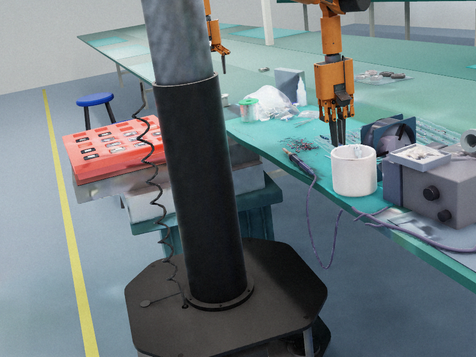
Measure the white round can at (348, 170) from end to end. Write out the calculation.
Actual size: about 8.6 cm
Opposite edges: (331, 172), (376, 169)
Apparent size = sqrt((376 - 331)^2 + (172 - 169)^2) = 45 px
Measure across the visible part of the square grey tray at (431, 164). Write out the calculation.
Actual size: about 8.6 cm
Opposite edges: (394, 150), (443, 164)
Apparent size = sqrt((443 - 394)^2 + (164 - 150)^2) = 51 px
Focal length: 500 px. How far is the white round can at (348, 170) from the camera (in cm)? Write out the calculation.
Distance = focal length * actual size / apparent size = 500 * 8.6 / 45 = 95.6 cm
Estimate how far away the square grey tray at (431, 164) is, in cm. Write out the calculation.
Distance = focal length * actual size / apparent size = 500 * 8.6 / 51 = 84.3 cm
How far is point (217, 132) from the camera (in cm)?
114.0
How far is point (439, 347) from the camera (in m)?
1.567
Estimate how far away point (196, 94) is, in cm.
109.0
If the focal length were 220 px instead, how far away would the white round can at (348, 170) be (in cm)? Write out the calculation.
Distance = focal length * actual size / apparent size = 220 * 8.6 / 45 = 42.0 cm
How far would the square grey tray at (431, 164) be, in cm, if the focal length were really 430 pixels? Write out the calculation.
Distance = focal length * actual size / apparent size = 430 * 8.6 / 51 = 72.5 cm
